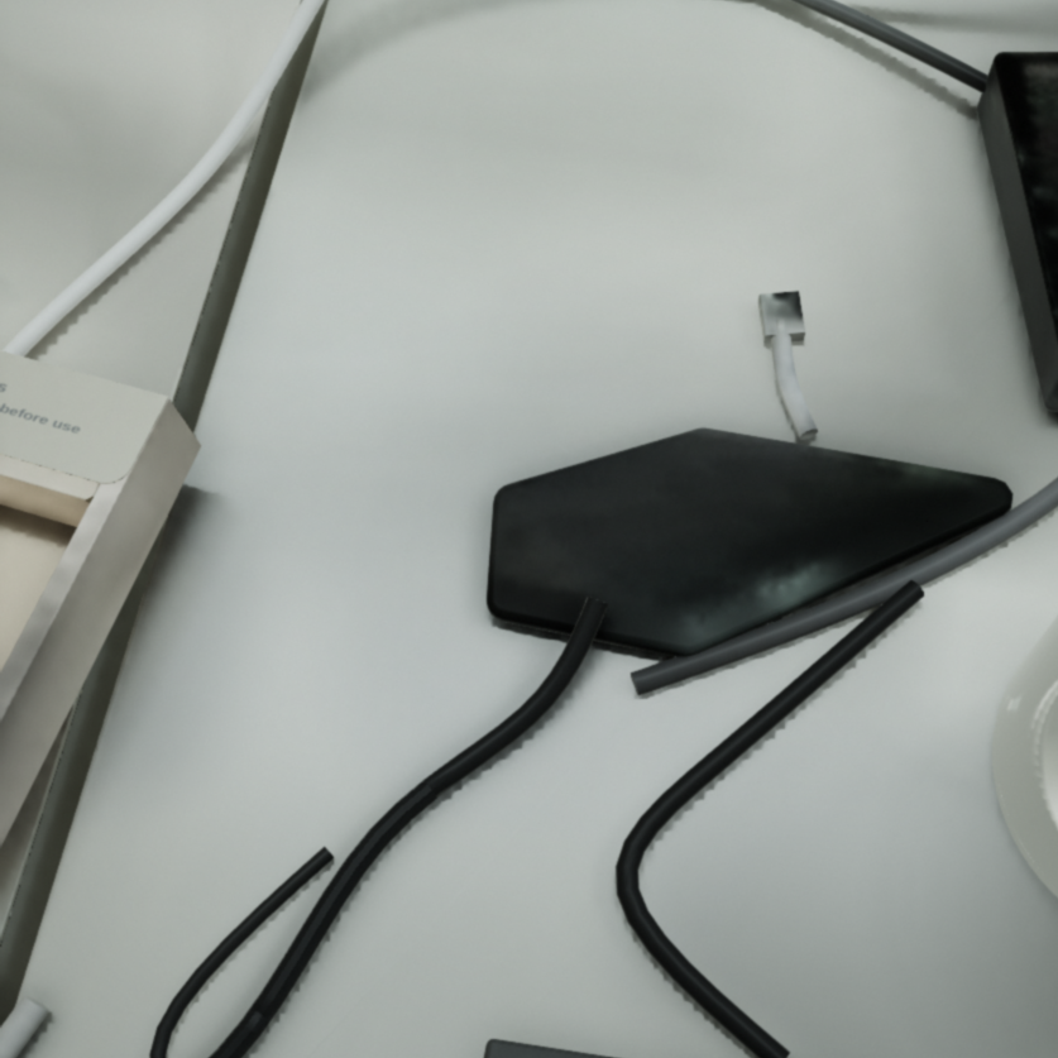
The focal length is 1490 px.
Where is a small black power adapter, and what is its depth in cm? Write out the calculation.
Location: (746, 549)
Edges: (486, 602), (944, 468)
Span in pixels = √((944 − 486)² + (602 − 468)²) = 477 px
Real span ≈ 13.4 cm
Distance from the camera = focal length × real span / span in pixels = 1490 × 13.4 / 477 = 41.9 cm
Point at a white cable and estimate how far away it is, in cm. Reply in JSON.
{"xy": [30, 1008], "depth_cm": 36.2}
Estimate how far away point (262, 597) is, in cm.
41.2
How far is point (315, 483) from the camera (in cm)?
42.5
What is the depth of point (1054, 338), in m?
0.423
